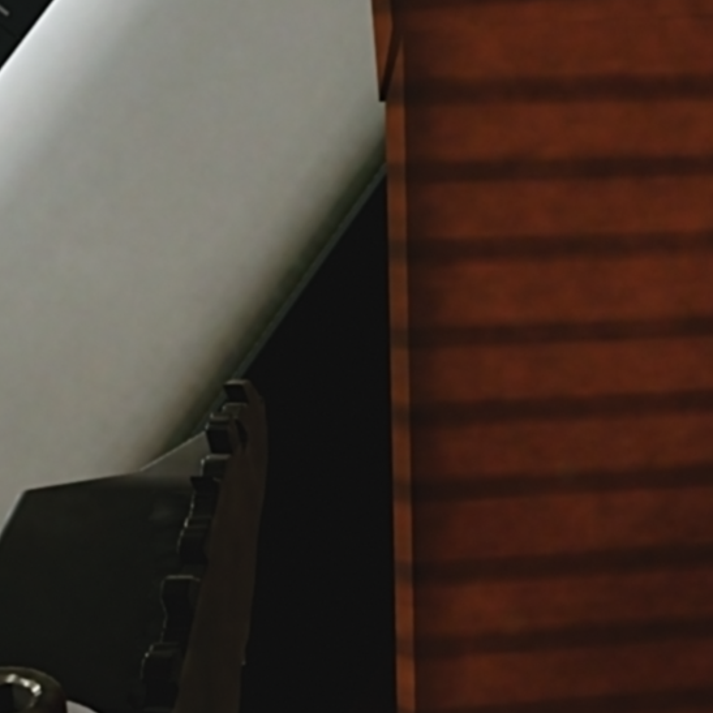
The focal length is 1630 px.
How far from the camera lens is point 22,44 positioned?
0.85 meters

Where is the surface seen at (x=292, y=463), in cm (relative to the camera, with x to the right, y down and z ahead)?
(-3.3, 5.5, 83.8)

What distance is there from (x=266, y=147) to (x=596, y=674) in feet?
2.39

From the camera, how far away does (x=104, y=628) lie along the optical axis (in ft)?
0.27

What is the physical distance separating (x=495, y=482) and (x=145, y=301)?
0.71 metres

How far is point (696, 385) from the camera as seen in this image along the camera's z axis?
14.7 cm

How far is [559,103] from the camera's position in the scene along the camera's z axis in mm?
142

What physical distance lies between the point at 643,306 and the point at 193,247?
0.71 metres

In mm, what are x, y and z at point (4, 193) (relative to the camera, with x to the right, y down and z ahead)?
(-177, -82, 818)

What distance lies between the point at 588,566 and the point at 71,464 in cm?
70.0

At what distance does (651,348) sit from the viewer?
0.15 metres

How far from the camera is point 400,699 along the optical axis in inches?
5.77

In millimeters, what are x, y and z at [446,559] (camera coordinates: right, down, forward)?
(8, 18, 144)

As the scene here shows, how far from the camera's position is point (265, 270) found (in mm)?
861

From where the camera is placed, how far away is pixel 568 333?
5.69 inches

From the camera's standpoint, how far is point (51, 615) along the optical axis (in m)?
0.08

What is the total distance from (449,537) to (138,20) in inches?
28.75
